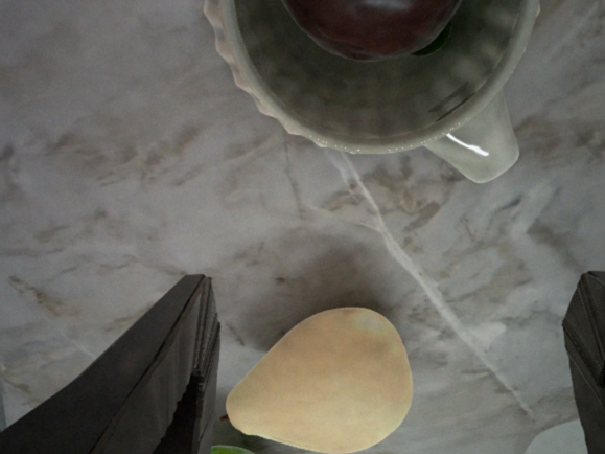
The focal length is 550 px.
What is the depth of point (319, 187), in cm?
24.9
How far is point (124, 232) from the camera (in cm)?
26.0
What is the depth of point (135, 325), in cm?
7.4
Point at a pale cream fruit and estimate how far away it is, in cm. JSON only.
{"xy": [309, 383], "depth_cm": 23.8}
